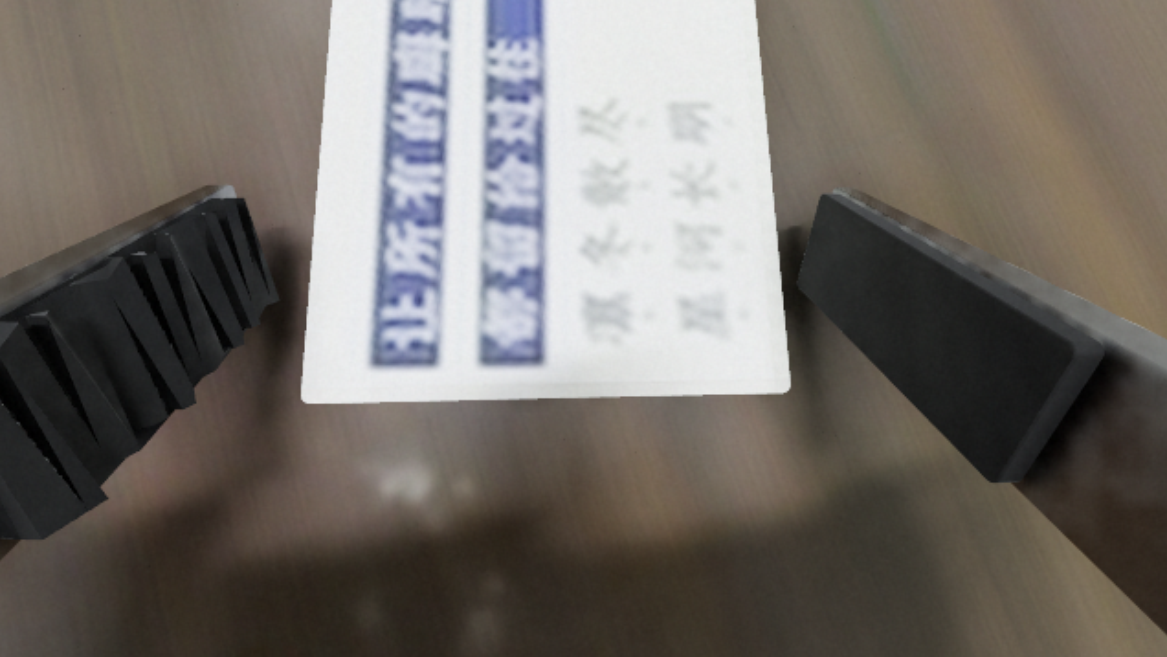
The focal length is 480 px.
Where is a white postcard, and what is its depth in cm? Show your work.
Pixel: (637, 202)
Opposite edges: (325, 88), (762, 88)
Size in the image = 762 - 325 = 437 px
Actual size ≈ 9.3 cm
Distance = focal length * actual size / size in the image = 480 * 9.3 / 437 = 10.2 cm
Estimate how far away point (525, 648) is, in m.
0.086
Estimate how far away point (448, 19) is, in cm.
10.4
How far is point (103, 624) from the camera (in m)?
0.081
